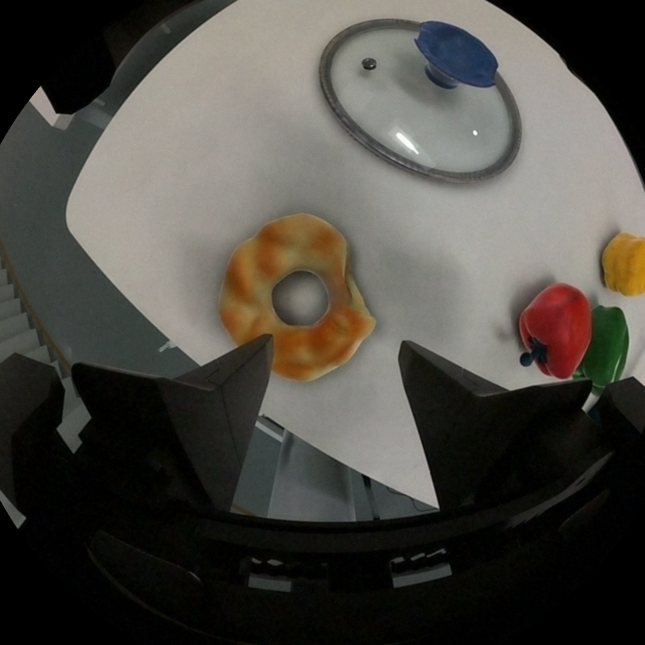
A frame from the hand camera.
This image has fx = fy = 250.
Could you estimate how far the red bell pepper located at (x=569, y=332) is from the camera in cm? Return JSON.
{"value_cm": 11.5}
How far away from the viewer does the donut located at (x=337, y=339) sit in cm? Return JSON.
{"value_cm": 14.8}
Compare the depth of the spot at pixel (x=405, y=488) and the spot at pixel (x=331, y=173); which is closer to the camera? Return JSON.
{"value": "spot at pixel (x=331, y=173)"}
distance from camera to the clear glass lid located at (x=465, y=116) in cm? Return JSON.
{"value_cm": 11.3}
